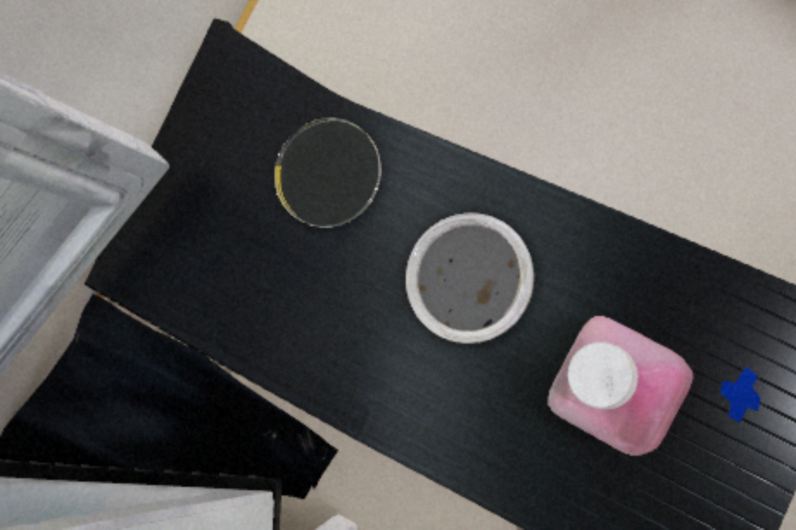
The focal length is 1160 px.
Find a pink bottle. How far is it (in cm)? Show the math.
Pixel: (610, 403)
Edges: (594, 436), (646, 338)
Size in the image = sqrt((646 - 594)^2 + (436 - 338)^2) = 111 px
True size: about 7.0 cm
Depth = focal length * true size / size in the image = 1160 * 7.0 / 111 = 73.2 cm
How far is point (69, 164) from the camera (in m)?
0.84
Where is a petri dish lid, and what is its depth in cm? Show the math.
Pixel: (337, 163)
Edges: (288, 212), (365, 134)
Size in the image = sqrt((365 - 288)^2 + (212 - 134)^2) = 110 px
True size: about 9.1 cm
Depth = focal length * true size / size in the image = 1160 * 9.1 / 110 = 96.0 cm
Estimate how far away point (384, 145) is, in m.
0.96
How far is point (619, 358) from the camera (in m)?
0.69
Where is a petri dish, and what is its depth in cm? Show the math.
Pixel: (475, 292)
Edges: (469, 212), (469, 343)
Size in the image = 343 - 212 = 131 px
True size: about 10.3 cm
Depth = focal length * true size / size in the image = 1160 * 10.3 / 131 = 91.2 cm
